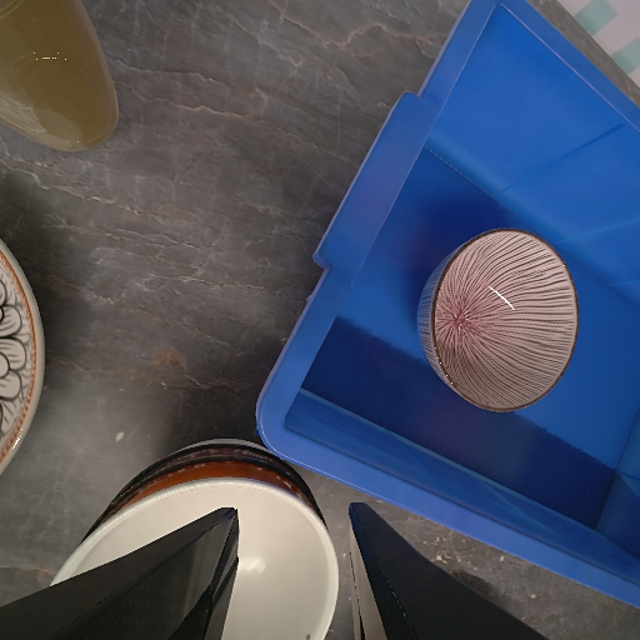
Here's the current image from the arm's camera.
Query: Which direction along each gripper axis, and how far, to get the fingertips on the striped bowl at pixel x=518, y=334?
Result: Right: 15.7 cm / up: 4.2 cm / forward: 14.8 cm
Query: How far must the arm move sideways so the gripper is aligned with pixel x=370, y=325?
Result: Right: 4.5 cm
Query: If the end effector travels 6 cm straight along where it's pointed, does it stop short of pixel x=370, y=325?
Result: Yes
Query: Please estimate how far pixel x=251, y=284 lies ahead of the gripper tips along its pointing axis.
Result: 13.9 cm
Query: Operator question: is pixel x=211, y=284 on the right of the gripper?
Result: No
